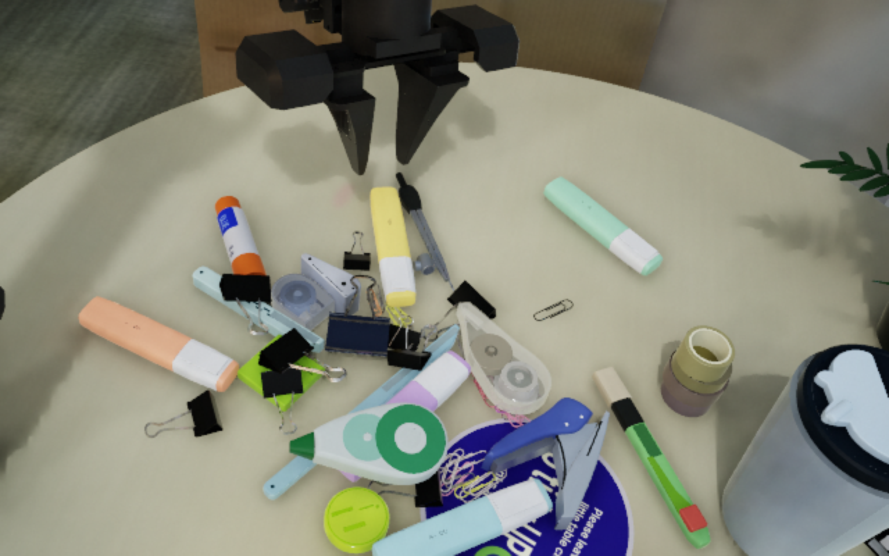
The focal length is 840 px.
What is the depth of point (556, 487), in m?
0.531
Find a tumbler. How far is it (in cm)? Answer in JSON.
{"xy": [779, 499], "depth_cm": 46.1}
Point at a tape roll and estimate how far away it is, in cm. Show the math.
Location: (691, 366)
Opposite edges: (690, 376), (720, 331)
Apparent span = √((720 - 690)² + (376 - 331)²) = 54 px
Physical span ≈ 3.7 cm
Depth = focal length × physical span / apparent span = 840 × 3.7 / 54 = 57.6 cm
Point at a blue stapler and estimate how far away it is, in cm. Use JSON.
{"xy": [584, 441], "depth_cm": 53.3}
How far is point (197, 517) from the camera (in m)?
0.489
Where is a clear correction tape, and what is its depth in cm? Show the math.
Location: (527, 391)
Opposite edges: (461, 336), (544, 404)
Apparent span = √((544 - 461)² + (404 - 336)²) = 107 px
Physical span ≈ 7.5 cm
Depth = focal length × physical span / apparent span = 840 × 7.5 / 107 = 58.9 cm
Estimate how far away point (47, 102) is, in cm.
180.6
